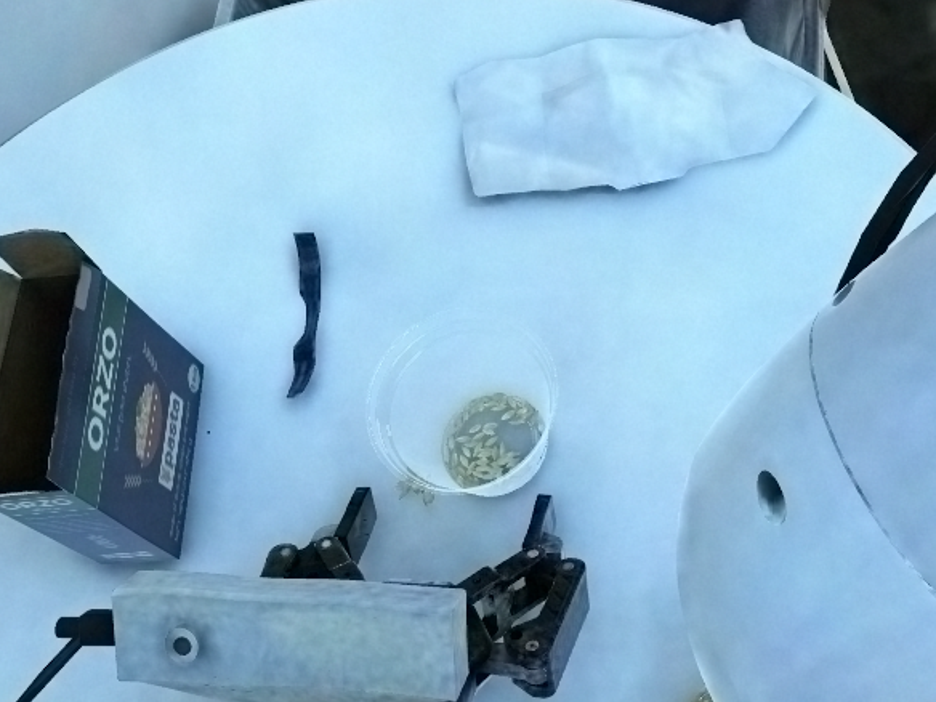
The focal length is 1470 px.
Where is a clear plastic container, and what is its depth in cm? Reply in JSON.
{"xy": [407, 401], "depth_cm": 74.1}
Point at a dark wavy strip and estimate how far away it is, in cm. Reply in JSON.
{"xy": [308, 274], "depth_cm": 82.5}
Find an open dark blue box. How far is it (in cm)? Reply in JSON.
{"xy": [68, 447], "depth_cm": 65.2}
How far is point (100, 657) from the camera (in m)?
0.744
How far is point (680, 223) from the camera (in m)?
0.817
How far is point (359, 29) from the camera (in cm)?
90.3
